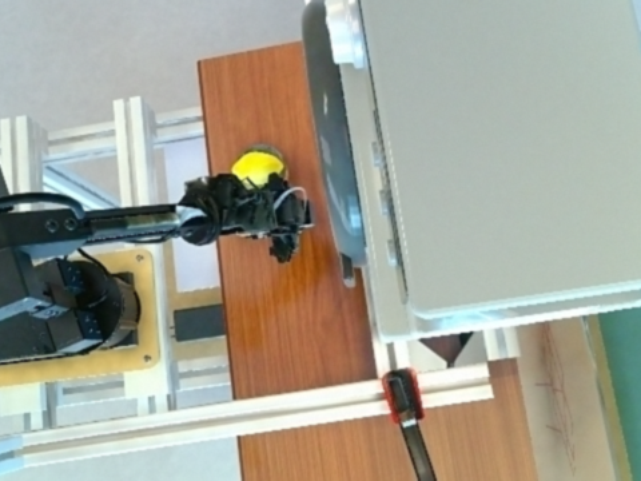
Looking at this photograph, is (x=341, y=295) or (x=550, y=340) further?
(x=341, y=295)

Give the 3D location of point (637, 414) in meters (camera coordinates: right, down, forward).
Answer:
(0.380, 0.209, 0.795)

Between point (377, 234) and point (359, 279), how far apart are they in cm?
38.8

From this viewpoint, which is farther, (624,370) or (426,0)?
(624,370)

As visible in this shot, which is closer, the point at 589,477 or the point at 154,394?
the point at 589,477

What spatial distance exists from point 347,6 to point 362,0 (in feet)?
0.110

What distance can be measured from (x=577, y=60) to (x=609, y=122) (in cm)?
3.7

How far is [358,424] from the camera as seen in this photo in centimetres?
79.4

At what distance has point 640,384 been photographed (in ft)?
2.534

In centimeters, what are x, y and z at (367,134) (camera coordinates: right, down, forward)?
(3.2, -7.3, 45.2)

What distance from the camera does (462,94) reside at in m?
0.350

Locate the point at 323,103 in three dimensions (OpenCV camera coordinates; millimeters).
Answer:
(3, -105, 508)

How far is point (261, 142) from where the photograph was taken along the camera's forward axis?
86.9 cm

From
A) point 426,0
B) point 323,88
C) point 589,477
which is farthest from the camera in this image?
point 589,477

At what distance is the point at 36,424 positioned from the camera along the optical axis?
2.590 ft

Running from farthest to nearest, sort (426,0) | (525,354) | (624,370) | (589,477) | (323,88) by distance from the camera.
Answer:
1. (525,354)
2. (624,370)
3. (589,477)
4. (323,88)
5. (426,0)

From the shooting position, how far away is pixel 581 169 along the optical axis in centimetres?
33.7

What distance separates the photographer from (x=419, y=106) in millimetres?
350

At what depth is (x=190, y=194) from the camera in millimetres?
567

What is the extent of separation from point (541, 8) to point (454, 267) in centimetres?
14.8

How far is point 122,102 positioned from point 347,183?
45.8 cm

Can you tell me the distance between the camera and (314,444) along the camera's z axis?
794 mm

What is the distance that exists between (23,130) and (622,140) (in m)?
0.760
